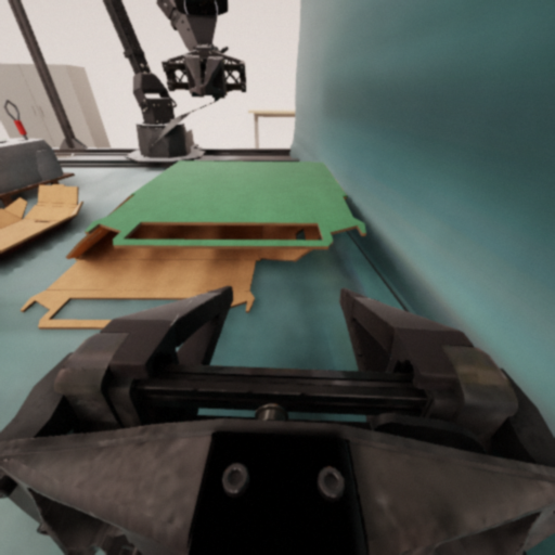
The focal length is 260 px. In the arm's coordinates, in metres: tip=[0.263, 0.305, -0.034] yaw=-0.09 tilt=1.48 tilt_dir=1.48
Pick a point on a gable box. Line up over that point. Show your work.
Gable box: pixel (220, 209)
Going straight down, the gripper lands at: (283, 355)
Offset right in the picture ≈ -0.059 m
Offset up in the picture ≈ 0.091 m
Picture right, in the arm's axes = (cos(yaw), sin(yaw)) = (cos(-0.09), sin(-0.09)) = (0.996, -0.090)
Picture up, in the arm's axes = (-sin(yaw), cos(yaw)) = (0.090, 0.996)
Move = offset right × picture right + offset up × picture up = -0.059 × (0.996, -0.090) + 0.091 × (0.090, 0.996) = (-0.051, 0.096) m
New position = tip + move = (0.263, 0.305) + (-0.051, 0.096) = (0.212, 0.401) m
Distance to move = √((-0.051)² + 0.096²) = 0.109 m
Lined up before moving (within 0.02 m)? 0.109 ≥ 0.02, so no
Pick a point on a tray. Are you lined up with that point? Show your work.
Tray: pixel (40, 222)
Going straight down, the gripper lands at: (283, 355)
Offset right in the picture ≈ -0.376 m
Offset up in the picture ≈ 0.226 m
Picture right, in the arm's axes = (cos(yaw), sin(yaw)) = (cos(-0.09), sin(-0.09)) = (0.996, -0.090)
Picture up, in the arm's axes = (-sin(yaw), cos(yaw)) = (0.090, 0.996)
Move = offset right × picture right + offset up × picture up = -0.376 × (0.996, -0.090) + 0.226 × (0.090, 0.996) = (-0.354, 0.259) m
New position = tip + move = (0.263, 0.305) + (-0.354, 0.259) = (-0.091, 0.564) m
Distance to move = √((-0.354)² + 0.259²) = 0.439 m
Lined up (within 0.02 m)? 0.439 ≥ 0.02, so no
